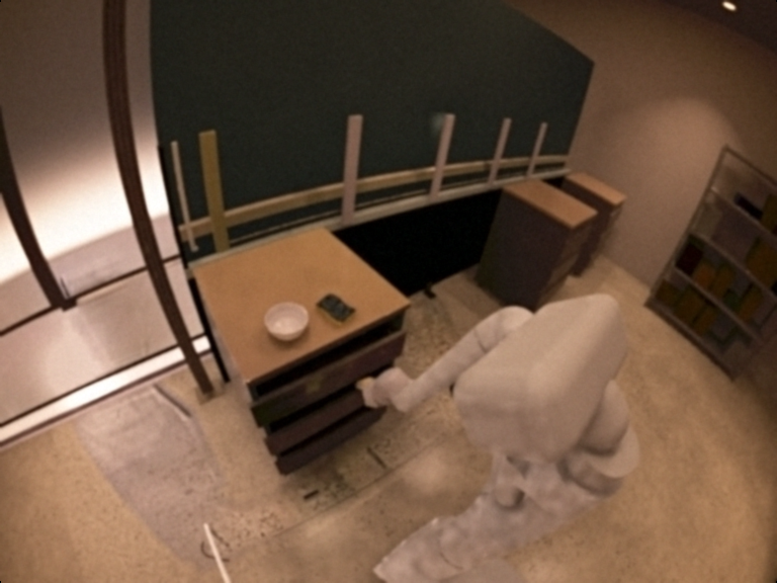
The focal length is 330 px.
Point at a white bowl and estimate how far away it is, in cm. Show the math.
Location: (286, 328)
Endpoints: (265, 321), (307, 321)
Size in pixels = 307 − 265 = 42 px
True size ≈ 12.2 cm
Depth = focal length × true size / size in pixels = 330 × 12.2 / 42 = 95.9 cm
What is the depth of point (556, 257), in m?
2.004
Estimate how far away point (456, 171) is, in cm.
207.8
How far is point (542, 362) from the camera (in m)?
0.263
